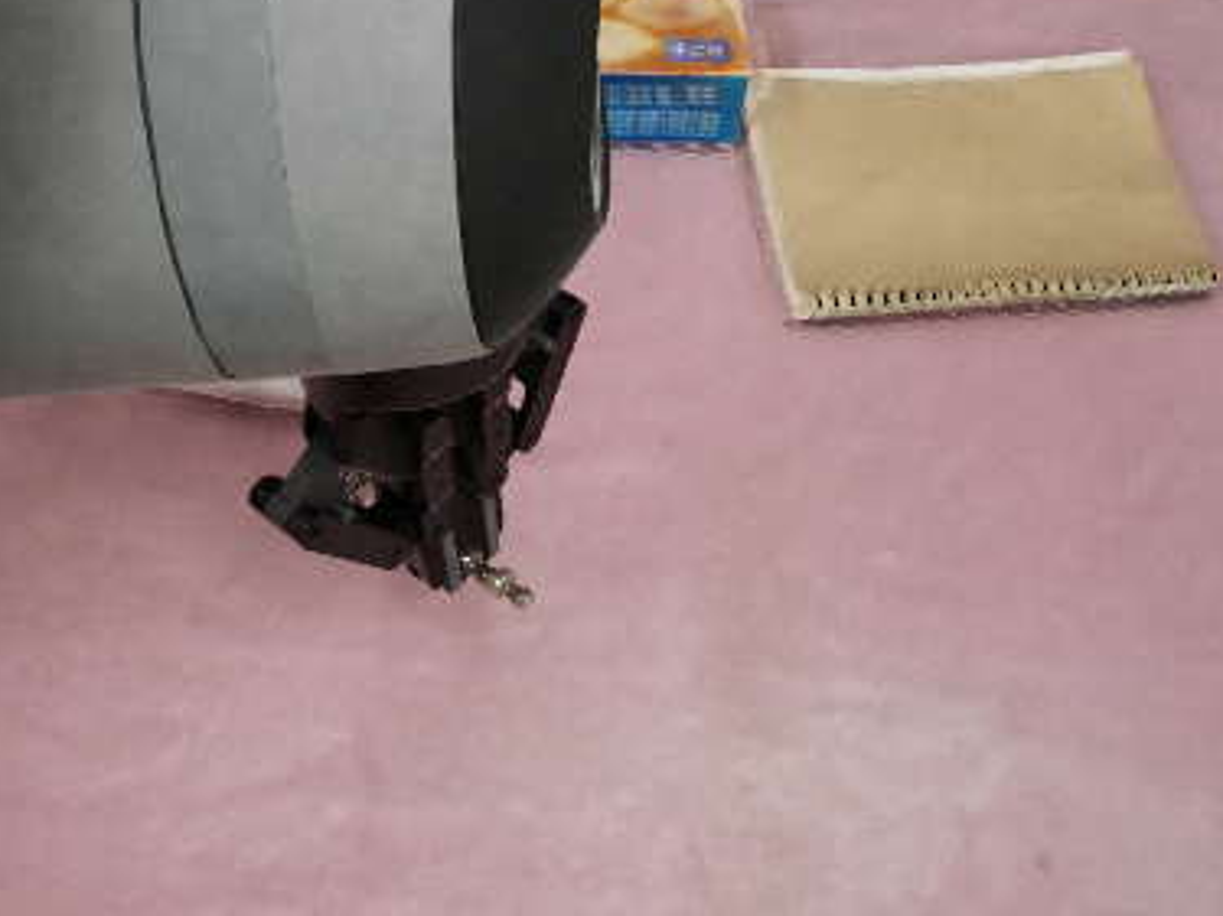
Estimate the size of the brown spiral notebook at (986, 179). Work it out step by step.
True size ~ 21.7 cm
Edge pixels: (759, 195), (1173, 166)
Size in pixels = sqrt((1173 - 759)**2 + (195 - 166)**2) = 415 px
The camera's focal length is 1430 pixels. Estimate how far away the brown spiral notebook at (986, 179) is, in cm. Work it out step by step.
Depth = focal length * true size / size in pixels = 1430 * 21.7 / 415 = 74.8 cm
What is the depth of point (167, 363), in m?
0.240
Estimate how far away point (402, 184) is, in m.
0.215
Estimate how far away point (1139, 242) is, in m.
0.697
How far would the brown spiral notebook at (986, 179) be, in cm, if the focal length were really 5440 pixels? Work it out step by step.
Depth = focal length * true size / size in pixels = 5440 * 21.7 / 415 = 284.5 cm
